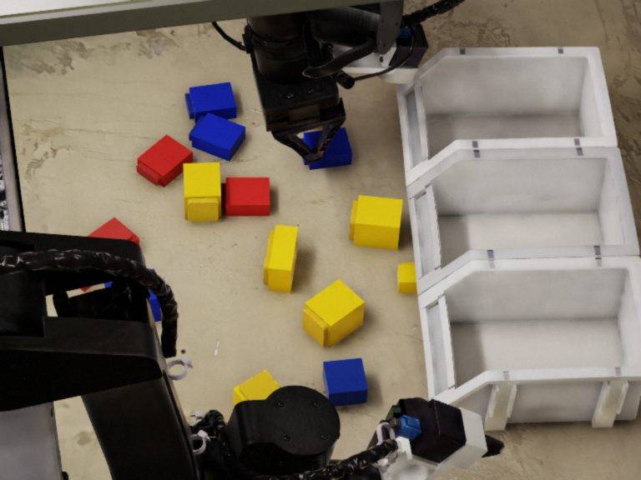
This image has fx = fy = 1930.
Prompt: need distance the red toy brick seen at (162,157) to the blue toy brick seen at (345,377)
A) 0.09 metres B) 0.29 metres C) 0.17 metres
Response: B

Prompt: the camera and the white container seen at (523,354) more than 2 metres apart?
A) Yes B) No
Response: B

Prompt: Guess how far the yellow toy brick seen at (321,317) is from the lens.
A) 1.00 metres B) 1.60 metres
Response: B

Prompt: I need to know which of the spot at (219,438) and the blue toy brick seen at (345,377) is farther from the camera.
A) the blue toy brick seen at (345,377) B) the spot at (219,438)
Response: A

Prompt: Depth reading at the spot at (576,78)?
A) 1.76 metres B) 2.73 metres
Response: A

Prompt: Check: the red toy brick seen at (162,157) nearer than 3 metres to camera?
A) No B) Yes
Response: B

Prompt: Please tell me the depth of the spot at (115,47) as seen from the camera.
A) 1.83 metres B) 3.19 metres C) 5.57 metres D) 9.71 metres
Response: A

